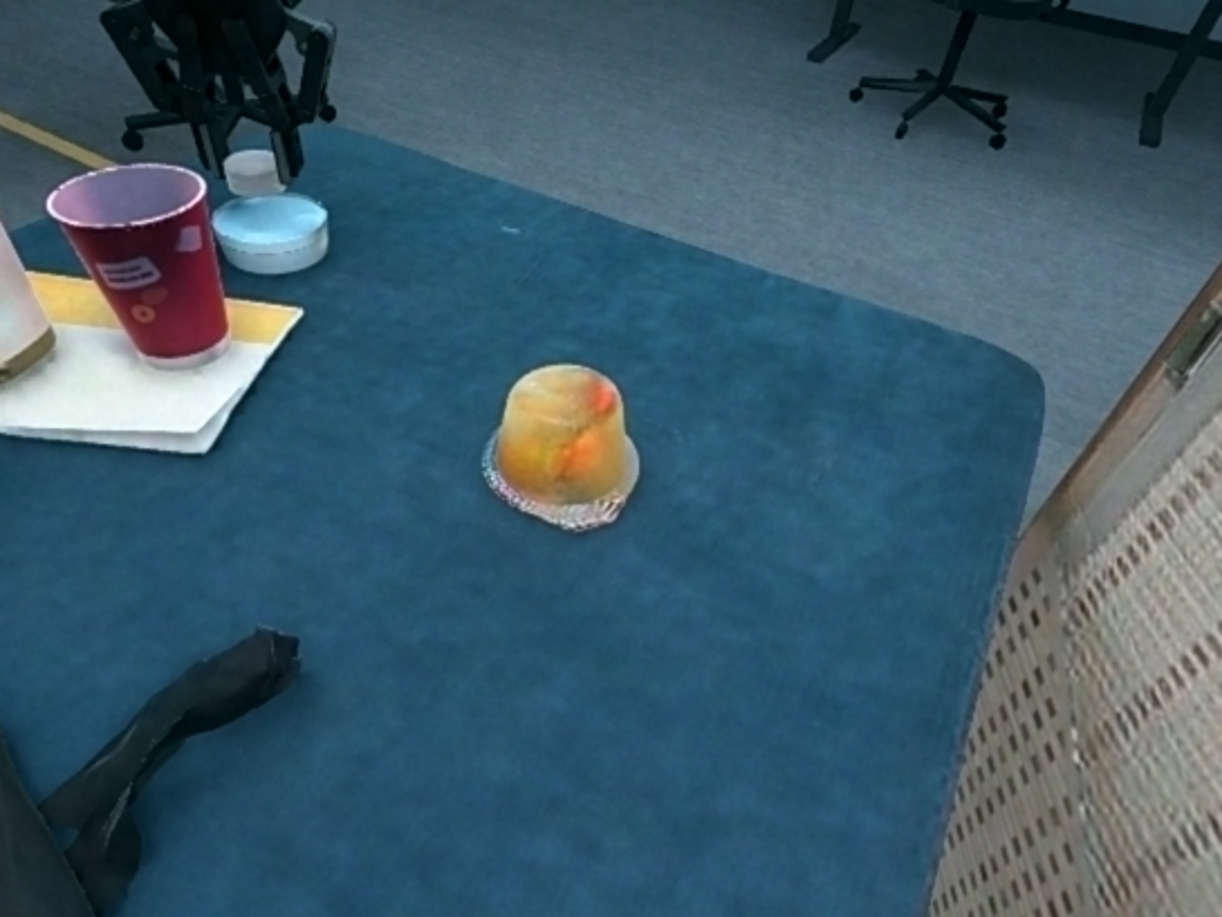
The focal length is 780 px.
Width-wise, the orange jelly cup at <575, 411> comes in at 84 millimetres.
